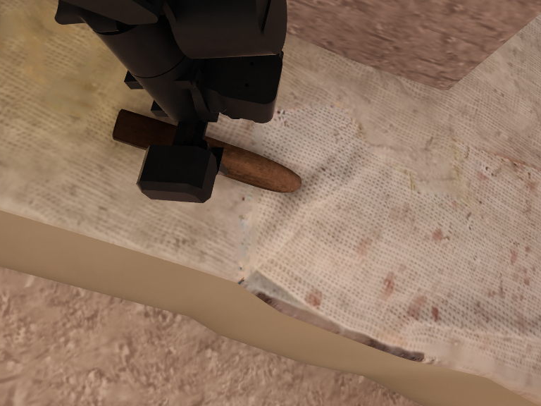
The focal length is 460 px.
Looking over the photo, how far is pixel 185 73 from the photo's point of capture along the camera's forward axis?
13.69 inches

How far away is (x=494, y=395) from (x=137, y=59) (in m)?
0.658

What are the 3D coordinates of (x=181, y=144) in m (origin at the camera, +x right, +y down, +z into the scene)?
(-0.075, -0.049, 0.389)

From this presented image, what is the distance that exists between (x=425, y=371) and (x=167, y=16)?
0.601 meters

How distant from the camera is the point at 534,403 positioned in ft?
2.062

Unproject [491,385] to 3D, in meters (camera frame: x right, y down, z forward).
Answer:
(0.303, 0.251, 0.637)

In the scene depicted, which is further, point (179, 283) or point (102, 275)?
point (102, 275)

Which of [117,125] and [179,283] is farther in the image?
[179,283]

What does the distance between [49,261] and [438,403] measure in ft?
2.340

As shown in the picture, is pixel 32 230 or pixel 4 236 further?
pixel 4 236

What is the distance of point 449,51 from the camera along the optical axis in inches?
23.61

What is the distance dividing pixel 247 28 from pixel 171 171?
14.0cm

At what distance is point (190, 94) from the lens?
367 mm

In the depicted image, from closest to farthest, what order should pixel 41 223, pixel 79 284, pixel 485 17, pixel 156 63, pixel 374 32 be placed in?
pixel 156 63 < pixel 41 223 < pixel 485 17 < pixel 374 32 < pixel 79 284

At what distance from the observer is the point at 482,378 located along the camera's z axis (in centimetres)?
62.3

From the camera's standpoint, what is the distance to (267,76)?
0.365 metres

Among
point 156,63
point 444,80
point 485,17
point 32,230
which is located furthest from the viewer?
point 444,80

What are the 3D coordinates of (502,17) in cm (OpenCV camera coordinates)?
(27.0, -21.5, 54.0)

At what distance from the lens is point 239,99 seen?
35.6cm

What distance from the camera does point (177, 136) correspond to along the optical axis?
39.3 centimetres

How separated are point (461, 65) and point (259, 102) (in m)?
0.388

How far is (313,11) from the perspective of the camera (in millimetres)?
572

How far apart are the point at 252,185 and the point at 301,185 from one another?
59 mm
